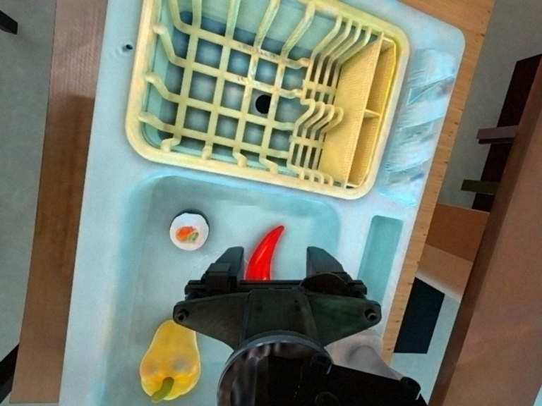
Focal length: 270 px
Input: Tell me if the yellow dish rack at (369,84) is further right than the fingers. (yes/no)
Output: Yes
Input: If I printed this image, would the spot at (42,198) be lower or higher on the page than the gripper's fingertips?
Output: Higher
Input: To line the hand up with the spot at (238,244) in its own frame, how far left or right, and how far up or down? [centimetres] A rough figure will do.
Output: Left: 3 cm, down: 1 cm
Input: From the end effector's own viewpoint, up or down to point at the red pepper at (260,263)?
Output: Down
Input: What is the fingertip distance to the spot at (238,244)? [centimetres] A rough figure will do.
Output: 8 cm
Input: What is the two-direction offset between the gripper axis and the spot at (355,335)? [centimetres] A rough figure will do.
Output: Right: 7 cm, down: 8 cm
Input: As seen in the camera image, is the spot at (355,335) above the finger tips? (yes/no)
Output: No
